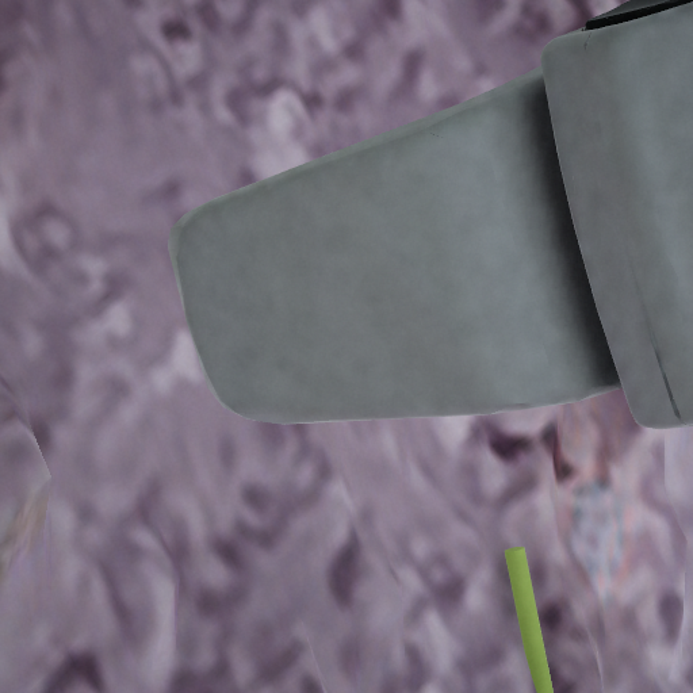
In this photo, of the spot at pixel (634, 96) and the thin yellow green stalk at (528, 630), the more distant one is the thin yellow green stalk at (528, 630).
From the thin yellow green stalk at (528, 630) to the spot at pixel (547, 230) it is 37.6 cm.
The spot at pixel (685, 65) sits 35.6 cm from the camera.
